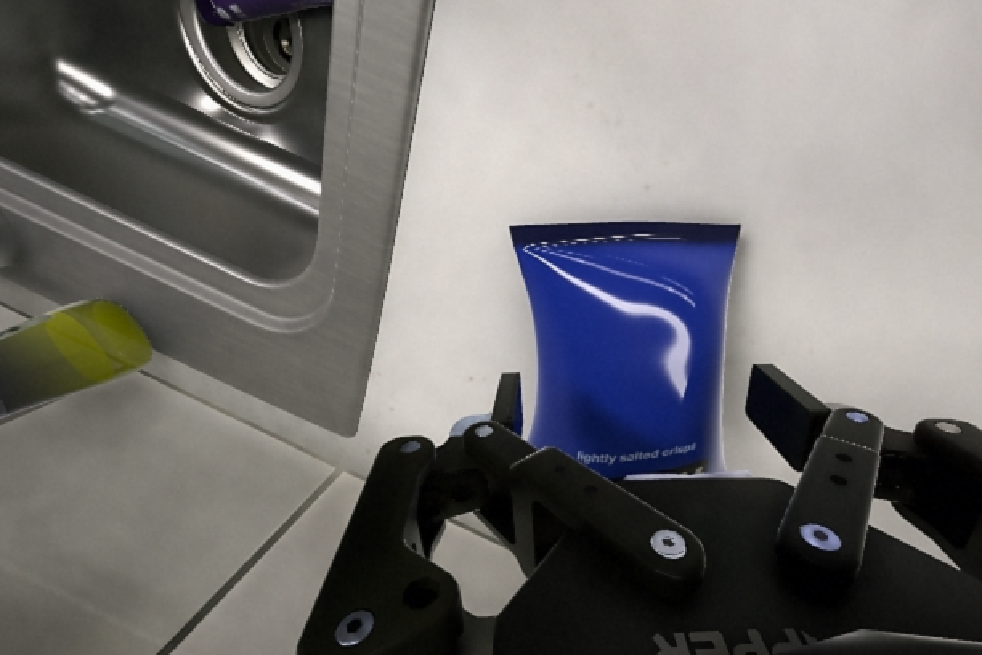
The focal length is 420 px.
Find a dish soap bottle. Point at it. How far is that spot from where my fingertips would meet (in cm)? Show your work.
Where the fingertips would meet: pixel (629, 377), depth ~ 17.0 cm
Dish soap bottle: pixel (64, 350), depth ~ 28.3 cm
Ahead = object depth - fingertip depth = 28.3 - 17.0 = 11.3 cm
Right of the fingertips ~ -35.9 cm
Down from the fingertips ~ -1.3 cm
Total distance = sqrt(ahead**2 + right**2 + down**2) = sqrt(11.3**2 + (-35.9)**2 + (-1.3)**2) = 37.7 cm
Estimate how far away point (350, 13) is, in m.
0.20
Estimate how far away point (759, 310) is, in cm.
21.2
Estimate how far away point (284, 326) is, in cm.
29.4
